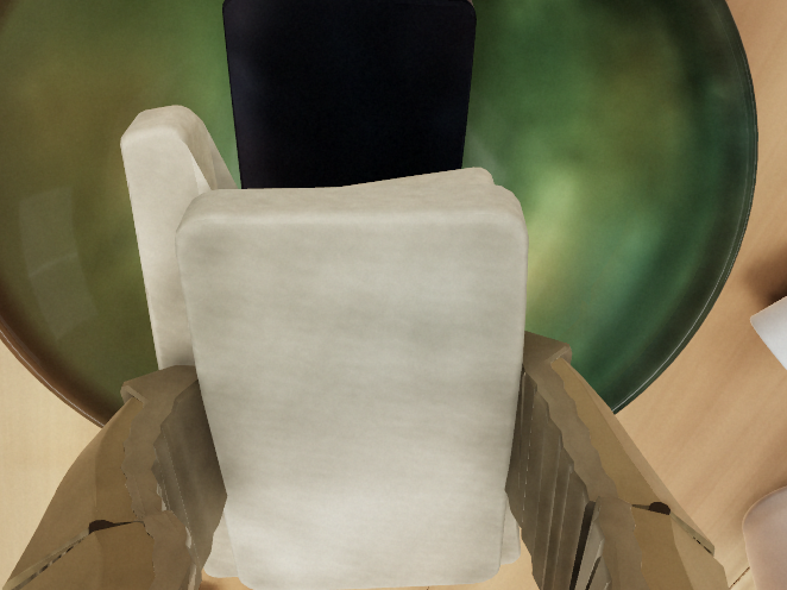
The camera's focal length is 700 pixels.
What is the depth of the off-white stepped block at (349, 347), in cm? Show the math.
Physical span ≈ 6.6 cm
Edges: (154, 347), (522, 347)
Span in pixels = 522 - 154 = 368 px
Distance = focal length * physical span / span in pixels = 700 * 6.6 / 368 = 12.6 cm
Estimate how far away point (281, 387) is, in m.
0.122
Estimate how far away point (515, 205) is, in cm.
10.8
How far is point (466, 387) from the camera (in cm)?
12.2
